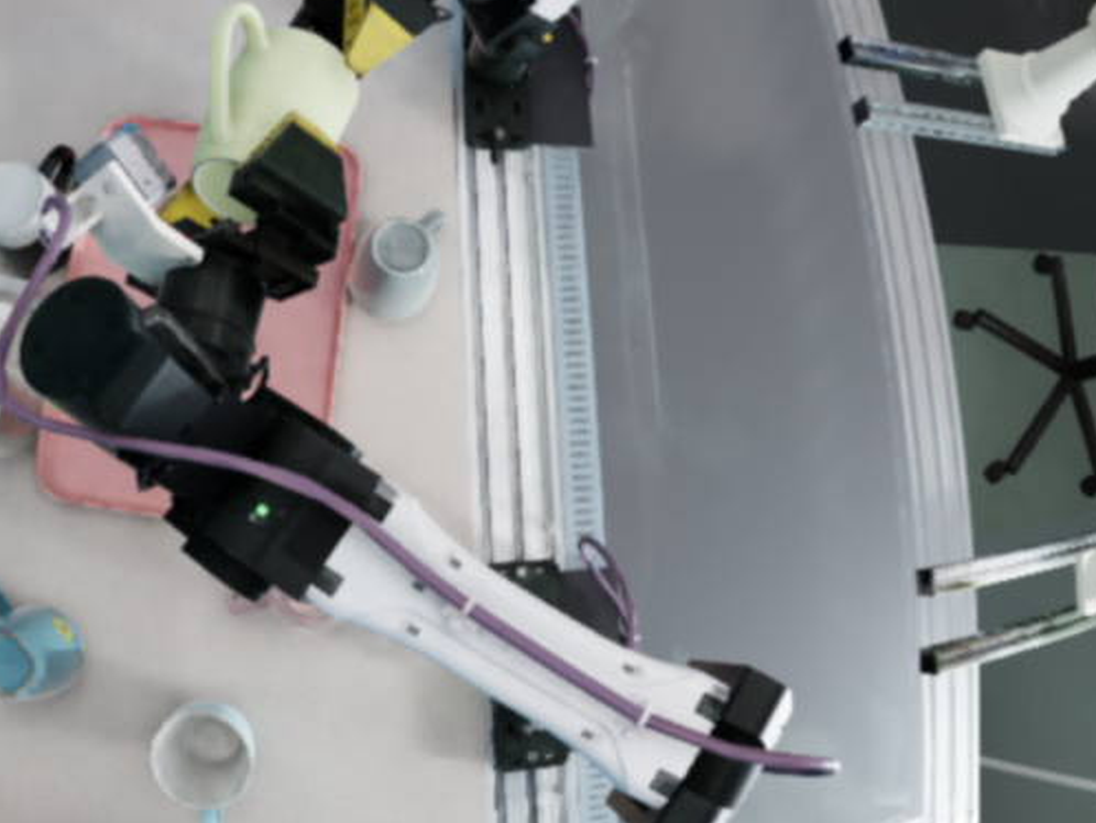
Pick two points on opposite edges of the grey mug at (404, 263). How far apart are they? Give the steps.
Physical size ≈ 7.4 cm
Opposite edges: (354, 256), (437, 269)
Size in pixels = √((437 − 354)² + (269 − 256)²) = 84 px
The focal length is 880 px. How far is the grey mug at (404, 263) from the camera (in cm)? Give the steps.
Distance = focal length × physical size / size in pixels = 880 × 7.4 / 84 = 77.5 cm
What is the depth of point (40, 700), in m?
0.655
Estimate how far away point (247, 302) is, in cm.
43.1
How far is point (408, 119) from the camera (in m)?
0.880
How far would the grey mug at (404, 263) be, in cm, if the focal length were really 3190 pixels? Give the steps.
Distance = focal length × physical size / size in pixels = 3190 × 7.4 / 84 = 281.0 cm
